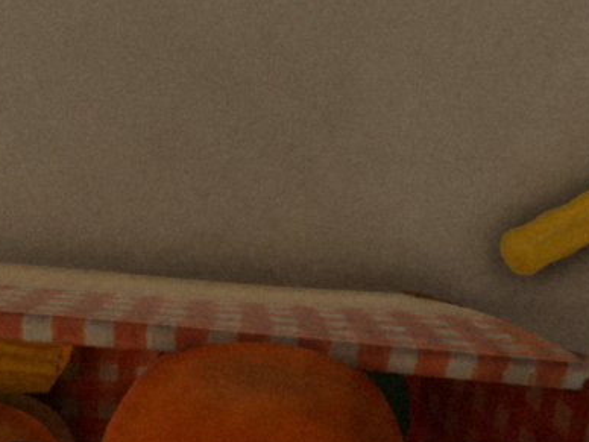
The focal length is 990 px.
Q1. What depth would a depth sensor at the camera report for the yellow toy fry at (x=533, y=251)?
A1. 0.263 m.

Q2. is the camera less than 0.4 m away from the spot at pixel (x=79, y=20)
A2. Yes.

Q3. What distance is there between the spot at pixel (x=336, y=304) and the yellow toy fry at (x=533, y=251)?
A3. 0.070 m.

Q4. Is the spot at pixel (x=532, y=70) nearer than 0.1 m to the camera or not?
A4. No.

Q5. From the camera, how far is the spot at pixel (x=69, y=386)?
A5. 0.275 m.

